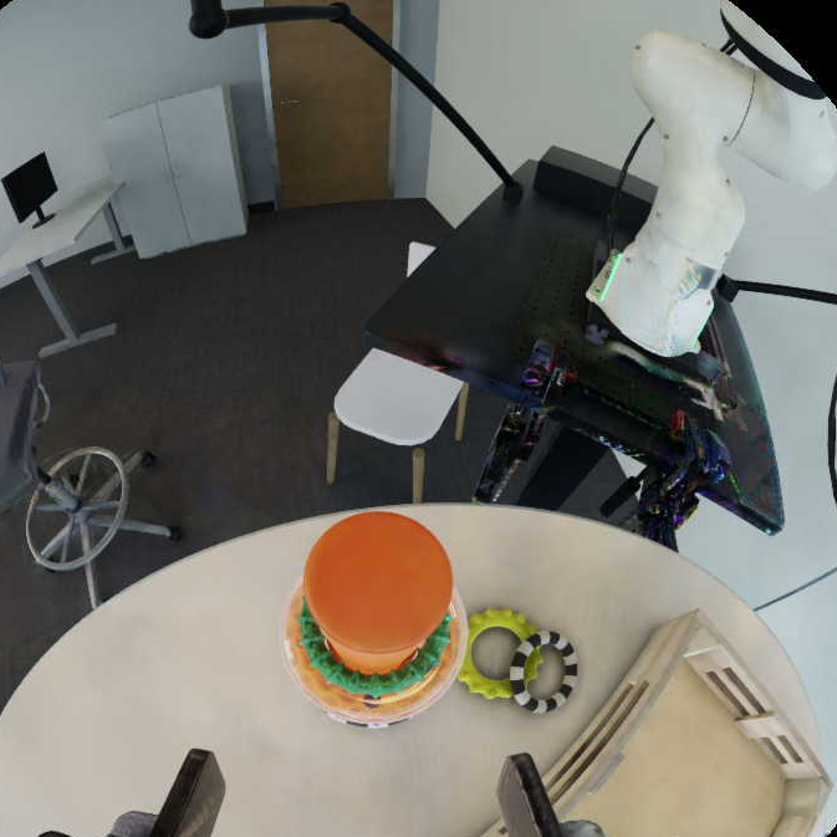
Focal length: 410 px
Please estimate the fingertips' distance from the striped ring near x=571, y=665. (Unit: centimetres) Answer in JSON.
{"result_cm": 21.2}
Is the yellow green ring near x=491, y=615 positioned to the left or right of the gripper in this frame? Answer in JSON.
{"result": "right"}
Is the target, the spot at pixel x=394, y=754, left or right of where the fingers are? Answer in JSON.
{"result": "right"}
Is the green ring near x=373, y=684 positioned less than 2 cm from the arm's fingertips? Answer in JSON.
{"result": false}
Find the depth of the yellow green ring near x=491, y=615. (Unit: centimetres) Answer in JSON.
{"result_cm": 26.8}
Sideways adjustment for the spot at pixel x=541, y=374, in centimetres? Answer in JSON. Use signs: + is right.
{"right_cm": 17.4}
